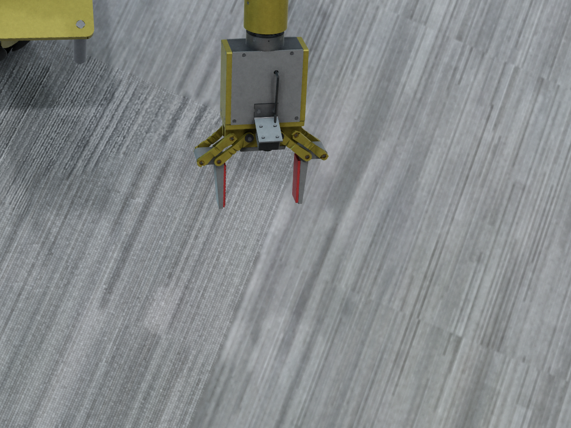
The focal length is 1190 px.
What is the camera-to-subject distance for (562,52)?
2.16 meters

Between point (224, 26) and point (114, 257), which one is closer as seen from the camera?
point (114, 257)

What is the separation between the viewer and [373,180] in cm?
204.0

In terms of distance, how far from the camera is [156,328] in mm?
1917

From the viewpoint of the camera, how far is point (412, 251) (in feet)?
6.64

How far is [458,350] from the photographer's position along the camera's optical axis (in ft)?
6.55

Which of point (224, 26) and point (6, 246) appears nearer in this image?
point (6, 246)

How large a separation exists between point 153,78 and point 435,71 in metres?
0.50

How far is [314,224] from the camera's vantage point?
200.4 centimetres

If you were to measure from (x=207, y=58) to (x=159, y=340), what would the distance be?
1.608ft

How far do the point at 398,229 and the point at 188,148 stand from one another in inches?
14.97

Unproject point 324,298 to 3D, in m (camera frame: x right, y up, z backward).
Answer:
(0.065, -0.141, -1.977)

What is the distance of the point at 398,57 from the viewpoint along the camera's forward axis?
6.891ft

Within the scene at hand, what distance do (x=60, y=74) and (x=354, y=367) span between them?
2.257 feet

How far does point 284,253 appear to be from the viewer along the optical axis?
1983mm

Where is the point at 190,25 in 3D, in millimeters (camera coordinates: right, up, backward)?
(-163, 323, -2047)

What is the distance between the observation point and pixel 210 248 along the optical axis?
1.96 metres

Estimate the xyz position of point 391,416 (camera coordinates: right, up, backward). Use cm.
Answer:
(17.3, -33.1, -195.1)

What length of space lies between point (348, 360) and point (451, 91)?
51.5 cm

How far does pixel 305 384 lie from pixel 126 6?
70.7 centimetres

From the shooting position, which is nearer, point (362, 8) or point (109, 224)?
point (109, 224)
